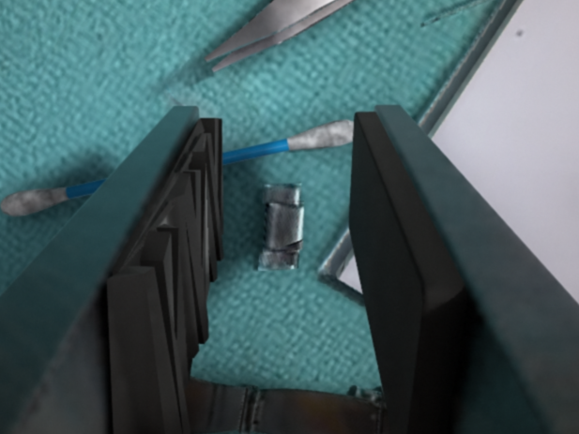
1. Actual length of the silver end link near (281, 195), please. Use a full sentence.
Physically, the silver end link near (281, 195) is about 1.8 centimetres in length.
